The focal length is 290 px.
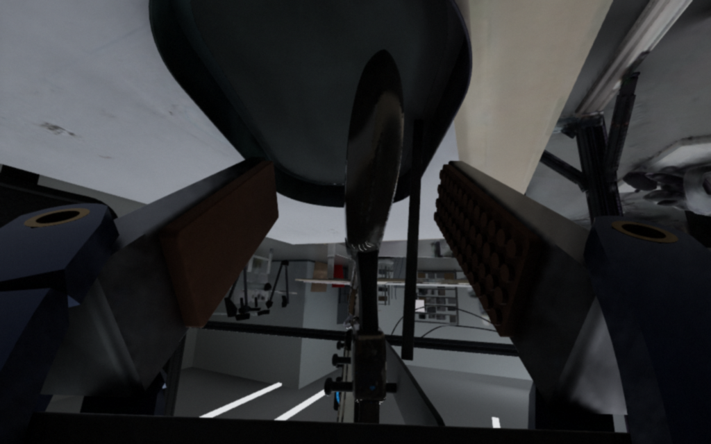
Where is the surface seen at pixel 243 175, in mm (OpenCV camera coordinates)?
(-30, -12, 76)

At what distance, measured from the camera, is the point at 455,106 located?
165 millimetres

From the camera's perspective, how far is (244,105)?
214 millimetres

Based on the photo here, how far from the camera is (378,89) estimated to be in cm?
10.4

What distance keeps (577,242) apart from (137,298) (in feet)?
0.210

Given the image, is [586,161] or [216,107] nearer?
[216,107]

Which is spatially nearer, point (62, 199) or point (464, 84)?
point (464, 84)

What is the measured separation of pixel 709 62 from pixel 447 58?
1.436 meters

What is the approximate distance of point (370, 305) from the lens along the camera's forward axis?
0.096 metres

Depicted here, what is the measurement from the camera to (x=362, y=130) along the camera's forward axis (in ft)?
0.322

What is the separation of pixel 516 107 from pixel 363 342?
9.61 inches

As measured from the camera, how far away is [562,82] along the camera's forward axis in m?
0.215

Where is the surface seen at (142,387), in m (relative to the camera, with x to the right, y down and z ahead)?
(-0.032, 0.025, 0.043)

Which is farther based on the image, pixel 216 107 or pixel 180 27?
pixel 216 107

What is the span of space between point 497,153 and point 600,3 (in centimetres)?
17.5

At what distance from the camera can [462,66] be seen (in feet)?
0.510

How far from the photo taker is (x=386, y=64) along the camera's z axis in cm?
11.2

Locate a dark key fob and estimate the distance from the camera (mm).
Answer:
(380,125), 98 mm
